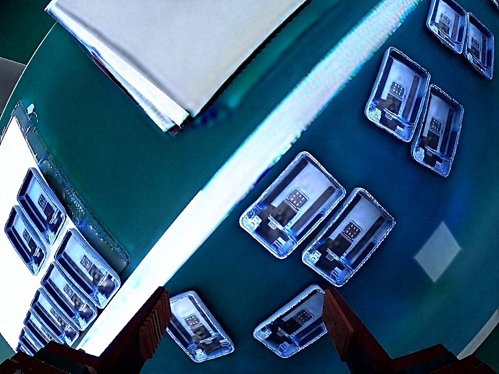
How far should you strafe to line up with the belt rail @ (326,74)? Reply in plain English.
Close to 8.5 cm right.

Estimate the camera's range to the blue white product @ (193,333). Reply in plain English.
Around 28.1 cm.

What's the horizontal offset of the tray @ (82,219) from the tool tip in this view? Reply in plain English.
Maybe 21.2 cm left.

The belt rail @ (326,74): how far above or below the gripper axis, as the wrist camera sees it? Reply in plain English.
18.2 cm up relative to the gripper axis.

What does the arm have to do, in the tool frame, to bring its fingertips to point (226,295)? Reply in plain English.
The gripper should go 2.5 cm left, 7.1 cm down and 13.4 cm forward.

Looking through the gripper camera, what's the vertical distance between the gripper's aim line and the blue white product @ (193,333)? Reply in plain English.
Roughly 13.3 cm down.

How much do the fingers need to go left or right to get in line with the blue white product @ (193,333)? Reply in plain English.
7.1 cm left, more or less.

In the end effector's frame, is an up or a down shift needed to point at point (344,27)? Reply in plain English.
To aim directly at point (344,27), the end effector must shift, in its own frame, up.

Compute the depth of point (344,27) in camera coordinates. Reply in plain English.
I'd estimate 23.7 cm.

